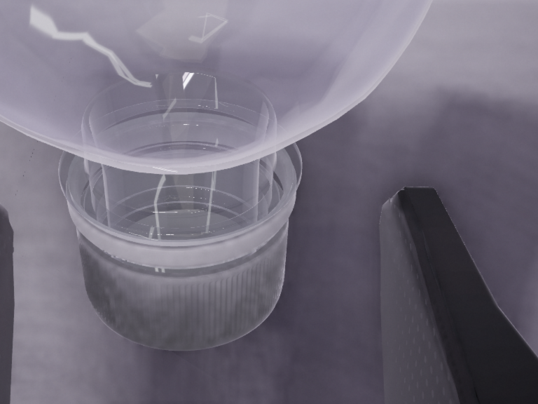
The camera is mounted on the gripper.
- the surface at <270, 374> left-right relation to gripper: Right.
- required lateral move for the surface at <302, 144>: Right.
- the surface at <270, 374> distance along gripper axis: 15 millimeters.
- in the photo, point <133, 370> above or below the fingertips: Below.
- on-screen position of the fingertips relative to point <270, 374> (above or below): Above.
